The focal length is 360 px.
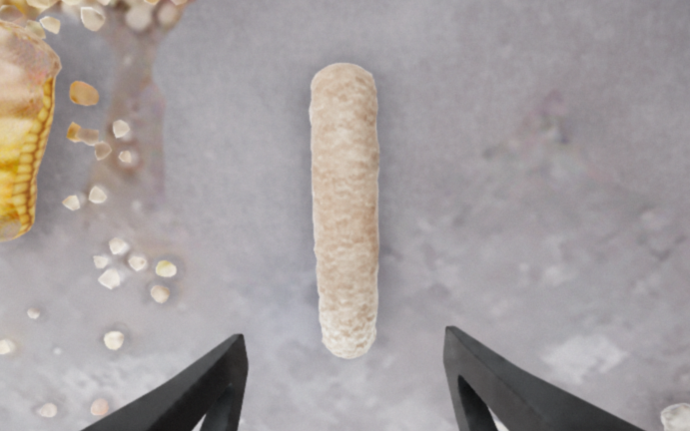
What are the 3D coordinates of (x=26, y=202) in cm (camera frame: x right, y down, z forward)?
(-12.2, -0.5, 14.1)

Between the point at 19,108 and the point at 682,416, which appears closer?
the point at 19,108

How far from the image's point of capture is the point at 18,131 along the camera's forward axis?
125mm

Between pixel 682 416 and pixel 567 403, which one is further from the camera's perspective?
pixel 682 416

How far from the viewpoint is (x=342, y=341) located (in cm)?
13.6

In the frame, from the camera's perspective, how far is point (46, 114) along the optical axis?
132 mm

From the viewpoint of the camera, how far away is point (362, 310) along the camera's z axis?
13.4cm

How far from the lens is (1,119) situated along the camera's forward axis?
121 millimetres

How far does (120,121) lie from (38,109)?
0.080 feet

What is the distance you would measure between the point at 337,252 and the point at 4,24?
0.430 feet

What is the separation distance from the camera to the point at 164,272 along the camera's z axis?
0.15 metres

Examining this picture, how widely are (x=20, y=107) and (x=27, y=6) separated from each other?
0.146 feet

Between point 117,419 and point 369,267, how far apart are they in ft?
0.28

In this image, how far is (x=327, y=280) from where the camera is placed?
0.13 metres

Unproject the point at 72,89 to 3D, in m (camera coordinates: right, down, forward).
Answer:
(-0.103, -0.048, 0.139)

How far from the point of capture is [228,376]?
3.79 inches

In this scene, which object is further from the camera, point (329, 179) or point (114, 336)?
point (114, 336)

